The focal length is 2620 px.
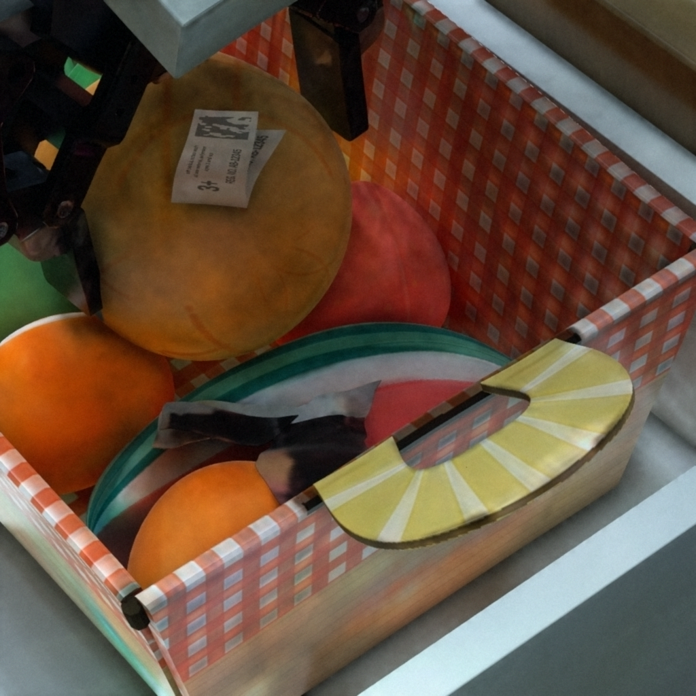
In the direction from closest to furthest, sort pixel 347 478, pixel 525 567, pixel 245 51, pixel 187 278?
pixel 347 478
pixel 187 278
pixel 525 567
pixel 245 51

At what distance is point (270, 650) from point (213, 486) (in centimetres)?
4.4

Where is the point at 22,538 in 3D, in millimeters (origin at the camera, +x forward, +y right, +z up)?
(718, -89, -52)

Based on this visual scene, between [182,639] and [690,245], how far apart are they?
0.16 m

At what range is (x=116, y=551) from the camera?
0.69 metres

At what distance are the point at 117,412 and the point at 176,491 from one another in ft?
0.16

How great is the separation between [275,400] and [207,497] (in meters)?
0.05

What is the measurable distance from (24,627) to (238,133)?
168 millimetres

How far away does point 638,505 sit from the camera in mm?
607

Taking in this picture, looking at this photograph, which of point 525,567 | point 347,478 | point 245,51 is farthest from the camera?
point 245,51

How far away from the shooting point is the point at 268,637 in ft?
2.13

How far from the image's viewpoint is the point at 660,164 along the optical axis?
68.5 cm

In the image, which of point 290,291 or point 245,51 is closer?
point 290,291

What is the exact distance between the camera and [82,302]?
2.263 ft

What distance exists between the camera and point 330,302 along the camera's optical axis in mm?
725

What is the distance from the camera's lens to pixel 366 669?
0.70m

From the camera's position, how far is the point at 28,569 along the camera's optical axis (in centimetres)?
73.0

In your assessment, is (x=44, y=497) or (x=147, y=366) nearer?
(x=44, y=497)

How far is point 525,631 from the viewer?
23.06 inches

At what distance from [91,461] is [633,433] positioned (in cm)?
14.7

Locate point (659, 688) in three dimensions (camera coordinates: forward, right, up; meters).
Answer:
(0.638, 0.076, -0.083)

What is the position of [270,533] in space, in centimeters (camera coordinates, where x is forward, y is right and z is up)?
(60.5, -1.8, -4.3)
